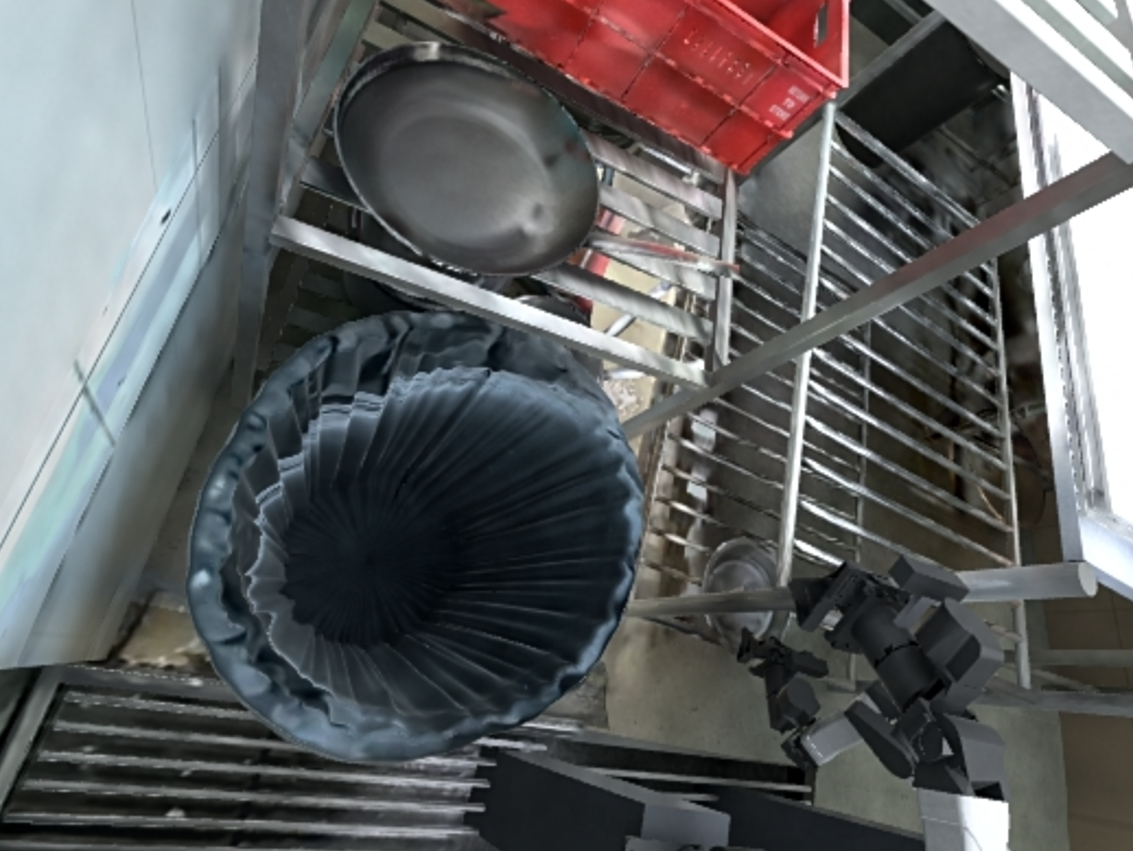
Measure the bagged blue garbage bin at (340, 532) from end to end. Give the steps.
Real size ≈ 50.4 cm
Endpoints: (401, 763), (429, 310)
Size in the image = √((429 − 401)² + (763 − 310)²) = 454 px
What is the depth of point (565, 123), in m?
0.920
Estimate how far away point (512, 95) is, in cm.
91.2
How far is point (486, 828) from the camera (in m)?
1.257
